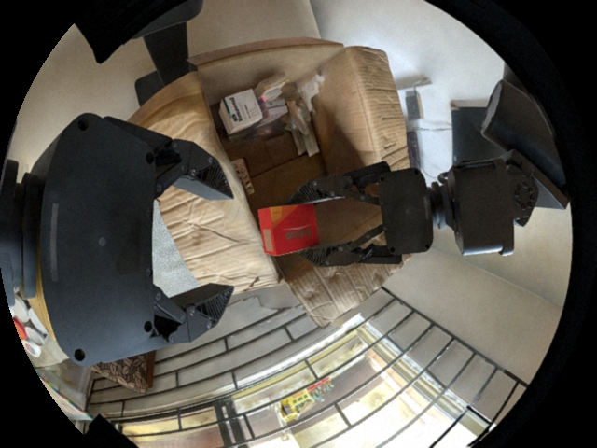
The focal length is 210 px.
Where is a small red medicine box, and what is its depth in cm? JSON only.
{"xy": [279, 222], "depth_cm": 23.0}
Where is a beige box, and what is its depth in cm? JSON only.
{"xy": [260, 90], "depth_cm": 31.9}
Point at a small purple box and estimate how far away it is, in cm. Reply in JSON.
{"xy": [268, 114], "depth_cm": 34.8}
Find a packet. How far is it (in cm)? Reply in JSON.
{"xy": [304, 143], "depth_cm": 51.4}
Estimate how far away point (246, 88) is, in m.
0.379
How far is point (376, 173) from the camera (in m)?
0.206
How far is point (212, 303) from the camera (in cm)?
13.8
